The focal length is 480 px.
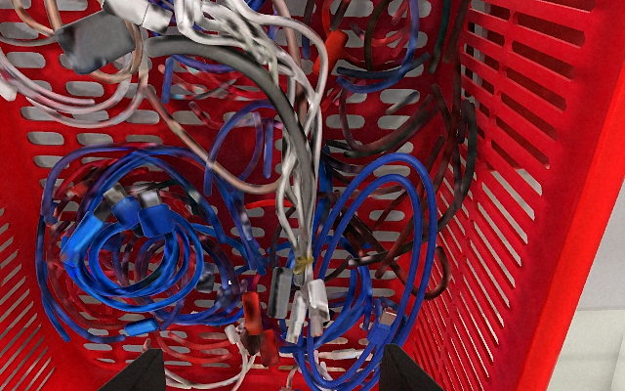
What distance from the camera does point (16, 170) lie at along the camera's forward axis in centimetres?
27.6

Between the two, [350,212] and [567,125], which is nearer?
[567,125]

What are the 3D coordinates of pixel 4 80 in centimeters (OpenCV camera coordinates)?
(-15.5, -5.8, 24.2)

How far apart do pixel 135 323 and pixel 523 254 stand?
0.821 ft

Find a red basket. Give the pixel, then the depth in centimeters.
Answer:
(597, 110), 12.7 centimeters

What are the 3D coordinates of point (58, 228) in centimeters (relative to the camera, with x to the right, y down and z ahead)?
(-15.5, 2.0, 29.2)

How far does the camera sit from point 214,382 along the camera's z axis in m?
0.35

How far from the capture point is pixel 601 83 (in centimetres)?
12.6

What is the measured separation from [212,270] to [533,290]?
19.9cm

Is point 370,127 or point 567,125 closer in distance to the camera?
point 567,125

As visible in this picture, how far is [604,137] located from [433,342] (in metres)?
0.17

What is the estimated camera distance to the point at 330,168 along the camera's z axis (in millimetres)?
259

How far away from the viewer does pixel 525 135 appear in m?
0.16

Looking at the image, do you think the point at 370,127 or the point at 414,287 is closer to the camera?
the point at 414,287

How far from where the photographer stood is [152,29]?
171mm

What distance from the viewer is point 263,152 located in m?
0.27

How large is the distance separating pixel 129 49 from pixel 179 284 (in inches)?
6.20

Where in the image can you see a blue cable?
(130,213)

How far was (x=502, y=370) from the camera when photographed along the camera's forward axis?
0.592 feet
